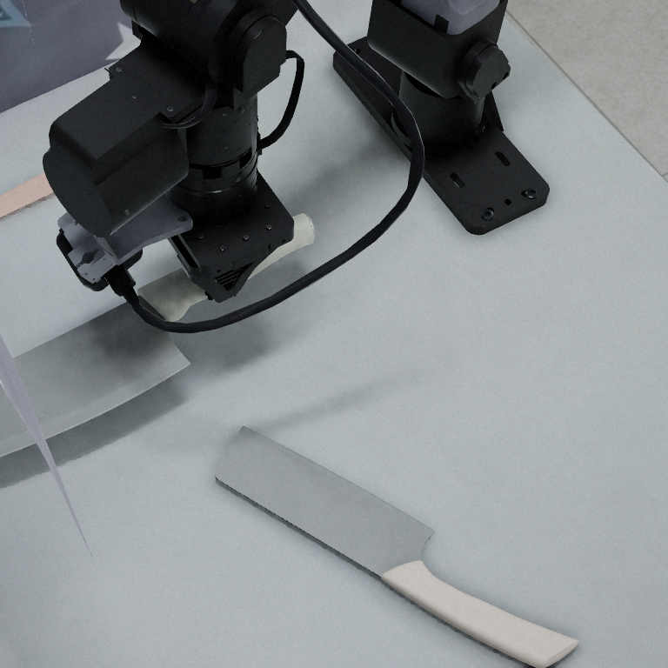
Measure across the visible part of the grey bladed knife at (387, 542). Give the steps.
Physical span ≈ 24.7 cm
Edge pixels: (230, 445), (566, 654)
Span in pixels = √((566 − 230)² + (654 − 445)²) = 396 px
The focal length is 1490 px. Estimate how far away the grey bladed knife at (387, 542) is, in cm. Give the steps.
Depth = focal length × physical span ÷ span in pixels = 1490 × 24.7 ÷ 396 = 92.9 cm
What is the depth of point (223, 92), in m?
0.793
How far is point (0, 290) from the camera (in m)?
1.050
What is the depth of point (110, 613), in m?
0.916
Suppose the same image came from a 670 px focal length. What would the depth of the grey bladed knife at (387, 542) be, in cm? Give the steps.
Depth = focal length × physical span ÷ span in pixels = 670 × 24.7 ÷ 396 = 41.8 cm
